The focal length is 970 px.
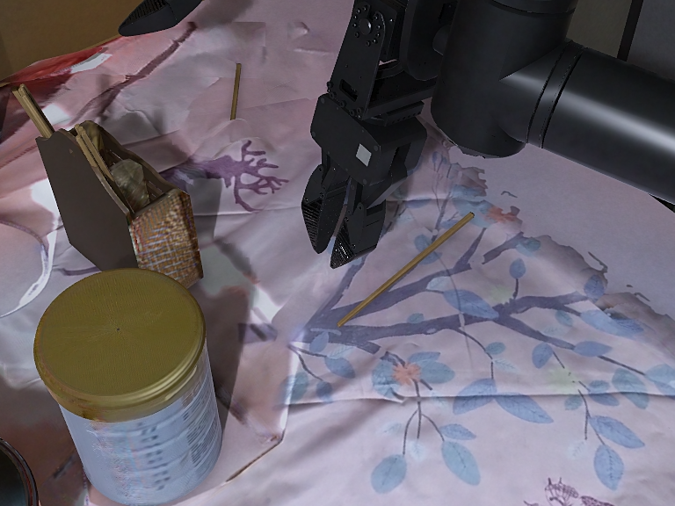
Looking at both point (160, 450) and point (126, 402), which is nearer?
point (126, 402)

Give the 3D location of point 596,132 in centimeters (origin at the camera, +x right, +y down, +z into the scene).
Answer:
(16.8, -7.9, 63.3)

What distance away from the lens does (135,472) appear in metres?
0.788

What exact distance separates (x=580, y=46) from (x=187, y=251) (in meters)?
0.453

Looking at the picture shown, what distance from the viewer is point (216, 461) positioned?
859 millimetres

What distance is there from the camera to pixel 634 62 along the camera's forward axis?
1239 mm

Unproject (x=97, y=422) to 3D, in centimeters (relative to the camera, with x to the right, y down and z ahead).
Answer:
(-18.2, 12.9, 73.3)

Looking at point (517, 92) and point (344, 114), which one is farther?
point (344, 114)

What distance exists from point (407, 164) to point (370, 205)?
0.156ft

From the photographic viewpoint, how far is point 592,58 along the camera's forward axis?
64.2 cm

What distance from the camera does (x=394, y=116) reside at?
0.763 metres

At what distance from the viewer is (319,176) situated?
0.851 m

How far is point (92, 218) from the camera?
0.925 meters

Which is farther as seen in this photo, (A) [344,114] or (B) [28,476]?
(A) [344,114]

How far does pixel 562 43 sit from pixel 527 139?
6.8cm

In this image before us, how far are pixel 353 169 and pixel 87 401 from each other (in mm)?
277

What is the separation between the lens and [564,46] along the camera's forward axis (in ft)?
2.121
